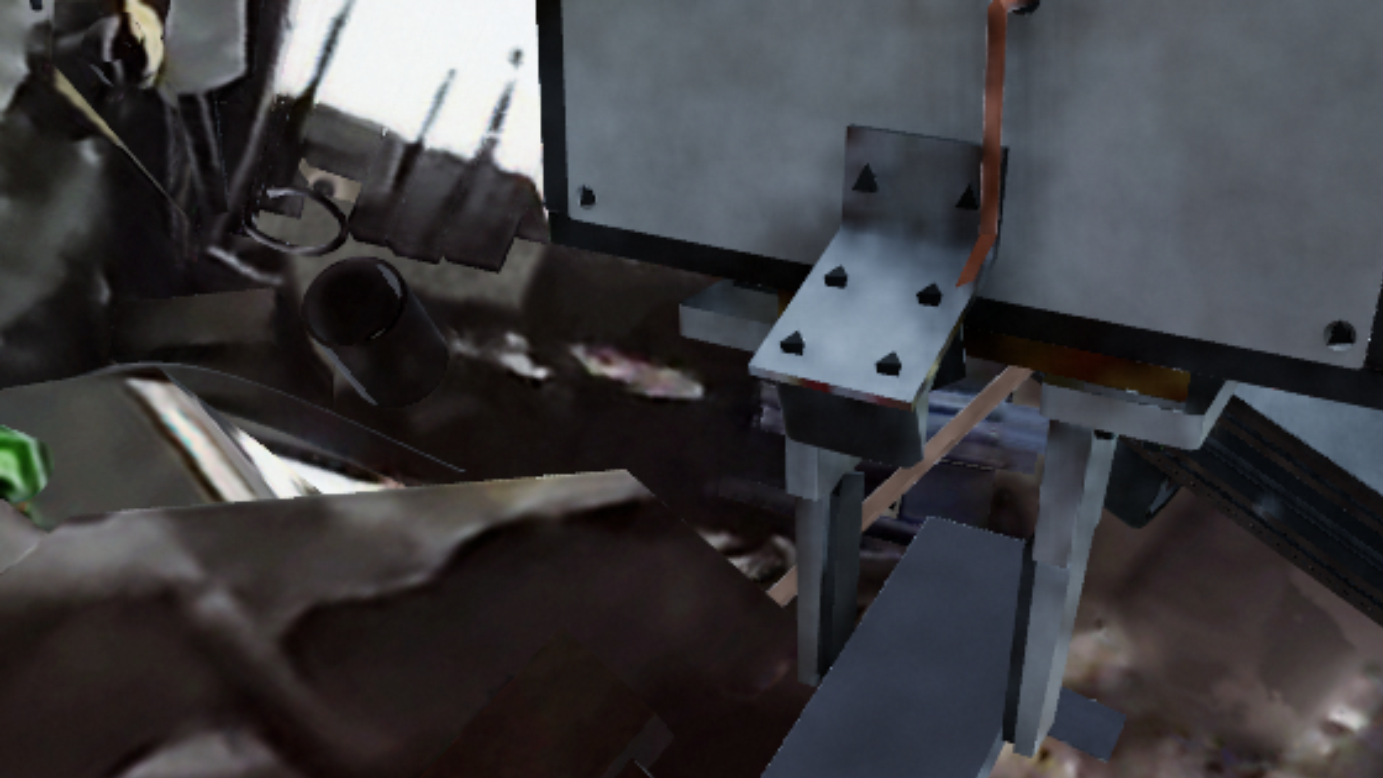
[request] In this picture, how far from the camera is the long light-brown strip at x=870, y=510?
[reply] The distance between the camera and the long light-brown strip at x=870, y=510 comes out to 0.58 m.
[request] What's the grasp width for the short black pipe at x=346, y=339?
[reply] The short black pipe at x=346, y=339 is approximately 0.09 m in width.
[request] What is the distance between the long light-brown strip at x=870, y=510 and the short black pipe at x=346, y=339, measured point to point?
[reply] The long light-brown strip at x=870, y=510 and the short black pipe at x=346, y=339 sit about 0.77 m from each other.
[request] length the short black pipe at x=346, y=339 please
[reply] The estimate for the length of the short black pipe at x=346, y=339 is 0.14 m.
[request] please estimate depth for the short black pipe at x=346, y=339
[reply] The distance from the camera to the short black pipe at x=346, y=339 is 1.22 m.
